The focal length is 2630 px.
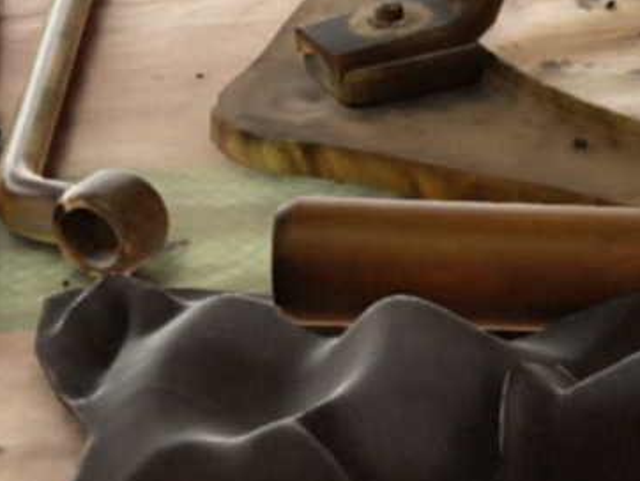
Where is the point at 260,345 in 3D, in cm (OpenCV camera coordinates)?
(-1.0, 1.8, 45.5)

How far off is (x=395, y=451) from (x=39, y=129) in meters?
0.16

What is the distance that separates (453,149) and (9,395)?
0.11 m

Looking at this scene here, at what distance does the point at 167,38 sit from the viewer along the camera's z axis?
60.6 cm

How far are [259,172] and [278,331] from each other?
0.09 metres

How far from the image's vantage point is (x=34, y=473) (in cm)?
44.1

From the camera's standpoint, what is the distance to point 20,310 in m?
0.49

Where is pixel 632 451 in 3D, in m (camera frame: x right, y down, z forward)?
(0.047, 0.032, 0.395)

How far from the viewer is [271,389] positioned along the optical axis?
0.45 meters

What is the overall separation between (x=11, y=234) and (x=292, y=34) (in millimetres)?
94

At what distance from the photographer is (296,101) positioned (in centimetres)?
55.0

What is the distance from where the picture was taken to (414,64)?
1.775 feet

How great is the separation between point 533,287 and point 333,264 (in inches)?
1.39

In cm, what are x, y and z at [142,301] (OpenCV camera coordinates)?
(-3.2, 1.1, 47.2)

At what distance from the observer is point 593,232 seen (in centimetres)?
46.0

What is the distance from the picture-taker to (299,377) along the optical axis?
0.45 m

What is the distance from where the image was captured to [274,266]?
0.47 meters
